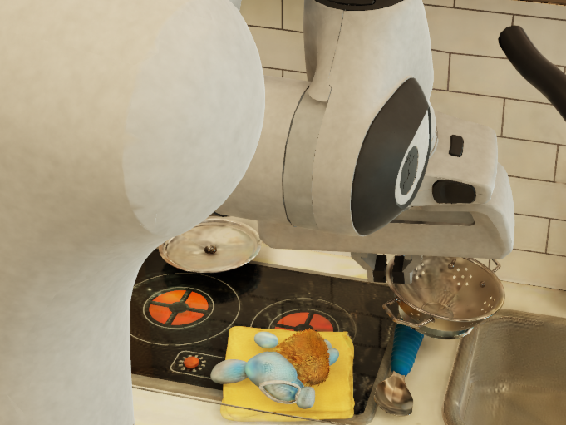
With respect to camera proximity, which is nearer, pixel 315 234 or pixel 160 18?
pixel 160 18

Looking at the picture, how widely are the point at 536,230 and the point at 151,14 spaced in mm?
708

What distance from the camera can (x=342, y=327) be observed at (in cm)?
103.8

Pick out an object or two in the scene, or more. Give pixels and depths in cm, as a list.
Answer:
- silver strainer (456, 316): 99.5 cm
- blue handled metal utensil (391, 389): 96.6 cm
- light blue plush toy (304, 350): 94.9 cm

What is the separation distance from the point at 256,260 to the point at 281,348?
19.1 centimetres

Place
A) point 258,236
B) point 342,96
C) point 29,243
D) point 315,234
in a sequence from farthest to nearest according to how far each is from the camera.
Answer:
1. point 258,236
2. point 315,234
3. point 342,96
4. point 29,243

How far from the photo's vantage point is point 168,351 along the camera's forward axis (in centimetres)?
101.1

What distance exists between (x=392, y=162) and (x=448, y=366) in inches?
12.33

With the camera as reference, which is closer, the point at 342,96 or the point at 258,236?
the point at 342,96

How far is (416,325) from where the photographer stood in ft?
3.044

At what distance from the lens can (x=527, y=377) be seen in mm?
1073

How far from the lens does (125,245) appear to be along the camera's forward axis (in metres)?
0.458

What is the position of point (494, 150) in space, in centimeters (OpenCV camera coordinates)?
(15.5, -4.6, 87.6)

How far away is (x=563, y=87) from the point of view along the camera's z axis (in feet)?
1.473

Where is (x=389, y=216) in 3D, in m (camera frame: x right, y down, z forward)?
(0.068, 0.003, 0.760)

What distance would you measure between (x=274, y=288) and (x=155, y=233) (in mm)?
646

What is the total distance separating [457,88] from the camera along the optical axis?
102.3cm

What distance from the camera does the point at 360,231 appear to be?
75.7 centimetres
